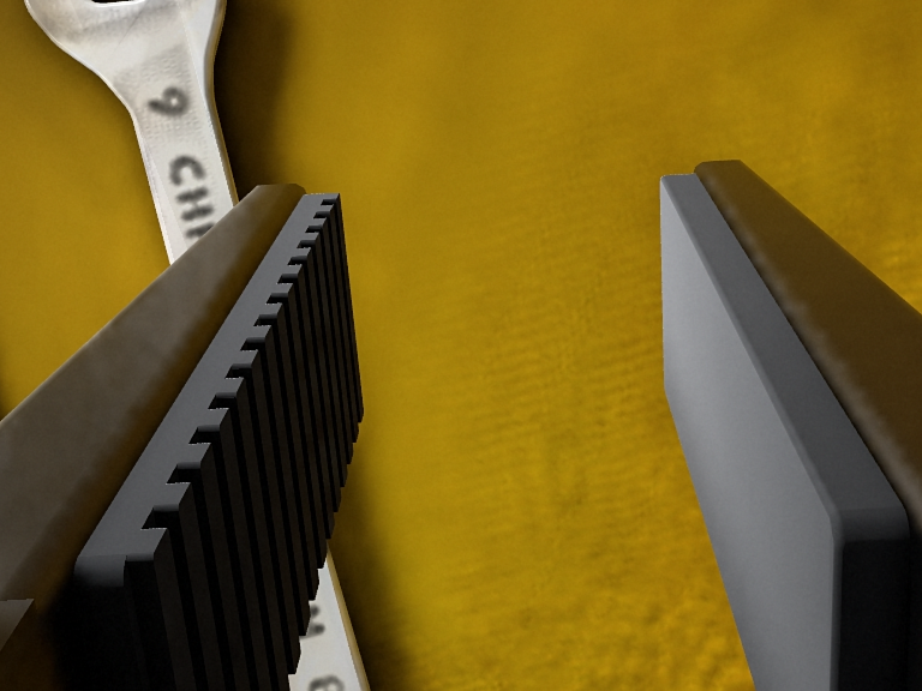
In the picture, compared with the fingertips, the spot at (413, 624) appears lower.
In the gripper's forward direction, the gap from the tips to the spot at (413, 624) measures 3.1 centimeters.
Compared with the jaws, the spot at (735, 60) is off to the right.
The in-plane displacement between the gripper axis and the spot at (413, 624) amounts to 1.3 centimeters left and 5.2 centimeters down.
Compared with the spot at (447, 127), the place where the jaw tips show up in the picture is lower.
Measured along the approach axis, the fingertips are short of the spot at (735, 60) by 5.4 centimeters.
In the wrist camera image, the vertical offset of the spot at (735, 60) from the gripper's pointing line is 1.3 centimeters up.
